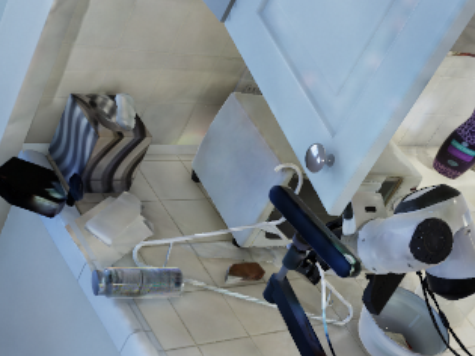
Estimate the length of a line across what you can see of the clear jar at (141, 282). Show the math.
Real size ≈ 15.5 cm
Opposite edges: (91, 282), (183, 282)
Size in pixels = 183 - 91 = 92 px
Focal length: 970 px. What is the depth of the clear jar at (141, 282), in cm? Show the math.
Depth = focal length * real size / size in pixels = 970 * 15.5 / 92 = 163.4 cm
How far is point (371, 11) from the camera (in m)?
1.039
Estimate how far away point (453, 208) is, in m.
1.458
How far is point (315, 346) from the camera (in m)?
1.346
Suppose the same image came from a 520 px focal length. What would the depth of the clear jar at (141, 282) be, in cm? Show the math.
Depth = focal length * real size / size in pixels = 520 * 15.5 / 92 = 87.6 cm
